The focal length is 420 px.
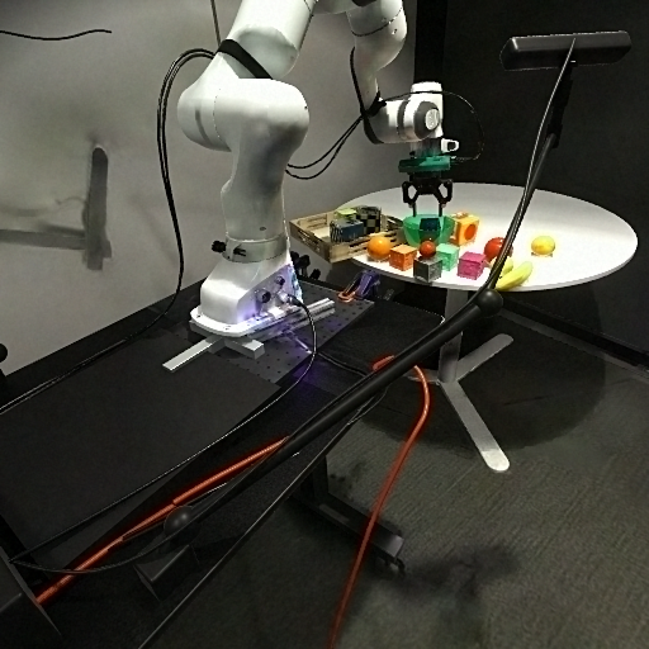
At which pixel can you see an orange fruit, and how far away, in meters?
(377,246), 1.199 meters

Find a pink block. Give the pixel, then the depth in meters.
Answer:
(472, 268), 1.098 meters

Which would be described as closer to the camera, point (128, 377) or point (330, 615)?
point (128, 377)

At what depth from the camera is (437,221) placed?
1262 mm

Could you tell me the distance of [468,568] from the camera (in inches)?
47.66

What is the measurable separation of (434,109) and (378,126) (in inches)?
5.52

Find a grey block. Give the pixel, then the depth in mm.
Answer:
(430, 268), 1092 mm

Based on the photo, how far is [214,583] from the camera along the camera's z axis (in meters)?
1.22

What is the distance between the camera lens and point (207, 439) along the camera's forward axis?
23.13 inches

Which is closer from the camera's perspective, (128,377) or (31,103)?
(128,377)

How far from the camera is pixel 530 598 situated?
1.14 meters

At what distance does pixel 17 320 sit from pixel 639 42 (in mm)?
2231

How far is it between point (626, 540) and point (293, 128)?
1461 millimetres

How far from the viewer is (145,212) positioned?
143.0 cm

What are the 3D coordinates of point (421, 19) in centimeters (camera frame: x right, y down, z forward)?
(42.9, -134.8, 187.0)

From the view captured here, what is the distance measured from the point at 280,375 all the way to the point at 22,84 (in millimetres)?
1088

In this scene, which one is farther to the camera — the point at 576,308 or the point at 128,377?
the point at 576,308

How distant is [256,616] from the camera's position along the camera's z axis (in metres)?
1.14

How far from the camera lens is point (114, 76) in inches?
48.42

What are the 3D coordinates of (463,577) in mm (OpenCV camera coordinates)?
(391, 713, 1191)

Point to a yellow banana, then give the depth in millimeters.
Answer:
(515,276), 1043 millimeters
